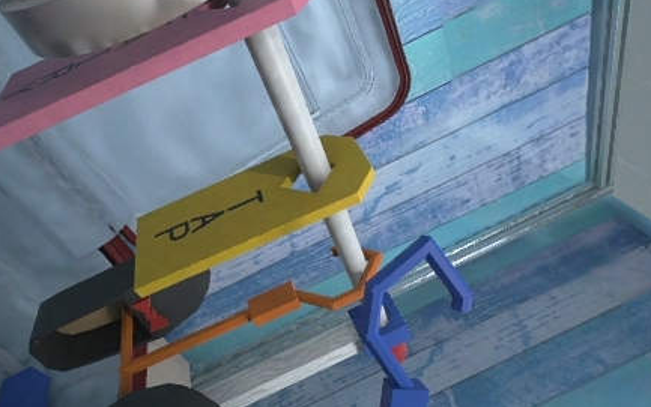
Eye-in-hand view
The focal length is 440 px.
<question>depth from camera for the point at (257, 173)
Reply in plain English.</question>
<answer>It's 24.3 cm away.</answer>
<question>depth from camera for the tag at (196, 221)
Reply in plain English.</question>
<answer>It's 23.0 cm away.</answer>
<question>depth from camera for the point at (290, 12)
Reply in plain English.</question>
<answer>It's 14.9 cm away.</answer>
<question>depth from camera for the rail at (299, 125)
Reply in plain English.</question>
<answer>It's 20.1 cm away.</answer>
